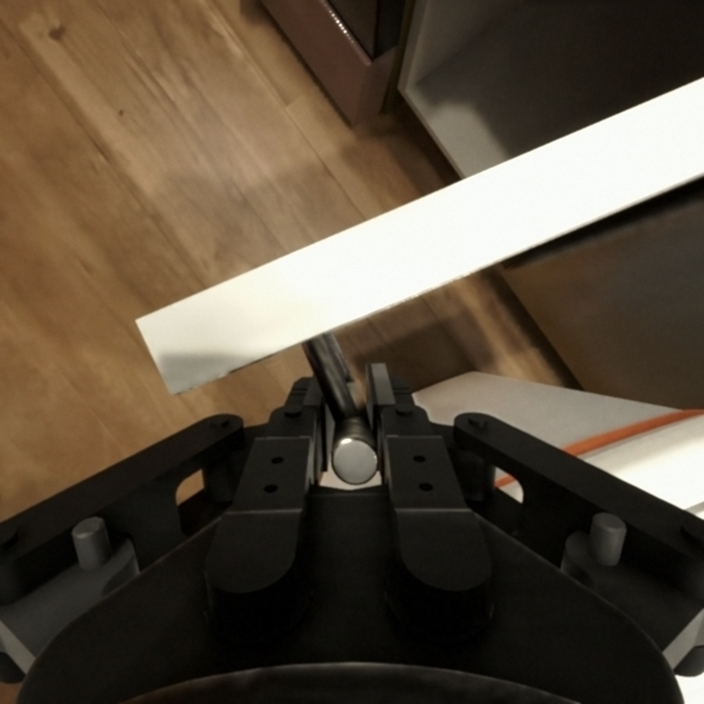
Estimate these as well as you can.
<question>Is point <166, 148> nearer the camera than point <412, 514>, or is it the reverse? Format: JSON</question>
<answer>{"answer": "point <412, 514>"}</answer>
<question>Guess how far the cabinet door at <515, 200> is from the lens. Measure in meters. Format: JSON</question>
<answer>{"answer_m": 0.079}</answer>
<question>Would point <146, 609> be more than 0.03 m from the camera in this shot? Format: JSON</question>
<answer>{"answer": true}</answer>
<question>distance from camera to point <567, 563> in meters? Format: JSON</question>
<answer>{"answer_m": 0.078}</answer>
